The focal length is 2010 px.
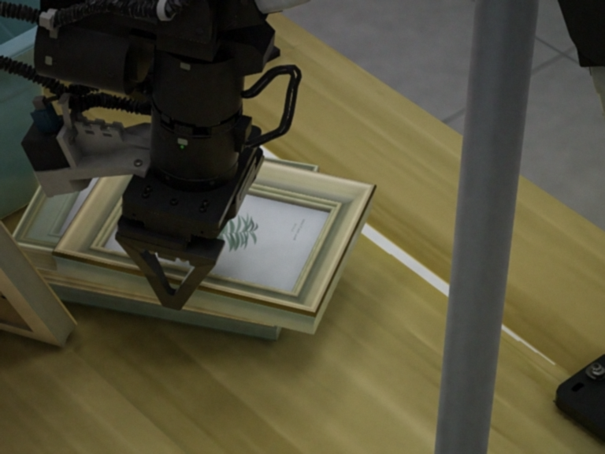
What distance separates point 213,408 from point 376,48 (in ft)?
5.41

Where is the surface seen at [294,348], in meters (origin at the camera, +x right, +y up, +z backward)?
(-0.006, -0.087, -1.433)

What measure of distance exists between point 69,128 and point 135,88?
55 mm

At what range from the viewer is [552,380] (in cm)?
141.4

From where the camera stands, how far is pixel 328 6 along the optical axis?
3.06 meters

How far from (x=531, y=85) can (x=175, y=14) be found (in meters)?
1.80

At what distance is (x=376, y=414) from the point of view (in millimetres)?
1385

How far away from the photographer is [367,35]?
3004 mm

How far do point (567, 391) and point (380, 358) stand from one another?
13.6 cm

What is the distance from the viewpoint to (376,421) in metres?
1.38

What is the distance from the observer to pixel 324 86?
167.0 cm

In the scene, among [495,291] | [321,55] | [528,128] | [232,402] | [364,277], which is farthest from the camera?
[528,128]

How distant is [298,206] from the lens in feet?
4.73

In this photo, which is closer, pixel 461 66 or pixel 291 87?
pixel 291 87

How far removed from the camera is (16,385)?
1400mm

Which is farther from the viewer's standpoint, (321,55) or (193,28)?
(321,55)

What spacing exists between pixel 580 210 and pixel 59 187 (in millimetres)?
1480

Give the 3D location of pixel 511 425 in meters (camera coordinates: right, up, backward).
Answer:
(0.144, -0.136, -1.380)

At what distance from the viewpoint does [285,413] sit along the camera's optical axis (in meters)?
1.39

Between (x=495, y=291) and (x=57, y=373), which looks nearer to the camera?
(x=495, y=291)

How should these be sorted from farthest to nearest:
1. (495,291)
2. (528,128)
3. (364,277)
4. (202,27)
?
(528,128), (364,277), (202,27), (495,291)

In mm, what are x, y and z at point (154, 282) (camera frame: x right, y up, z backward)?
(-97, -37, -1321)

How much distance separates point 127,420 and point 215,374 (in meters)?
0.07
